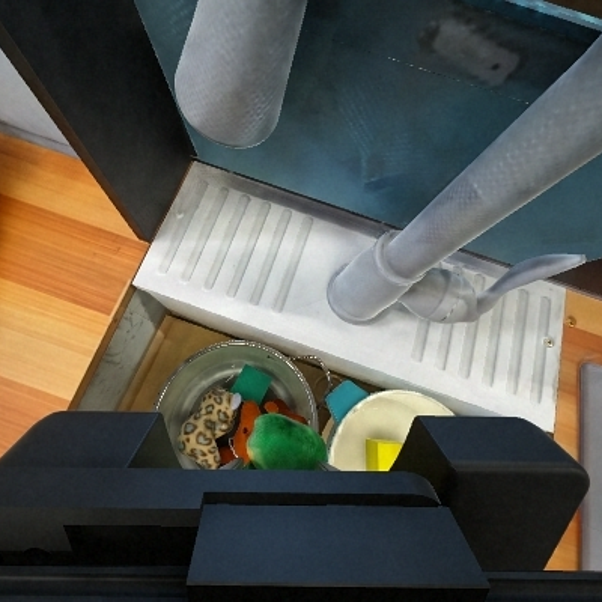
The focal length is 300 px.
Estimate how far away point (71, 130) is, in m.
0.132
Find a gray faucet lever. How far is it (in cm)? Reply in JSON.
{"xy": [446, 298], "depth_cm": 16.9}
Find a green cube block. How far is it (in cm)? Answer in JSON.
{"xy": [253, 390], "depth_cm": 27.2}
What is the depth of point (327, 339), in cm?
22.1
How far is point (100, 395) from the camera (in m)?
0.237
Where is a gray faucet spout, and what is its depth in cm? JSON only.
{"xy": [581, 119], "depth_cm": 6.6}
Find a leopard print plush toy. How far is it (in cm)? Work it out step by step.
Position in the image: (221, 416)
Opposite edges: (188, 418), (226, 432)
Apparent size = sqrt((226 - 188)**2 + (432 - 418)**2) = 40 px
Real size ~ 3.5 cm
Depth = focal length * real size / apparent size = 300 * 3.5 / 40 = 26.2 cm
